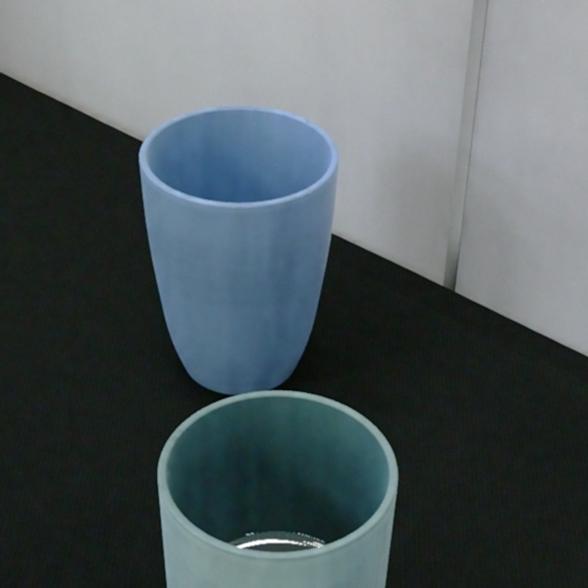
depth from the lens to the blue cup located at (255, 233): 53.7cm
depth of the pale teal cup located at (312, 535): 47.7cm
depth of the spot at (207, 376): 59.6cm
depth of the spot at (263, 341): 57.6cm
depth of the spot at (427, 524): 54.6cm
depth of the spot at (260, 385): 59.9cm
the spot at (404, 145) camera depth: 65.1cm
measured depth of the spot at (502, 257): 64.2cm
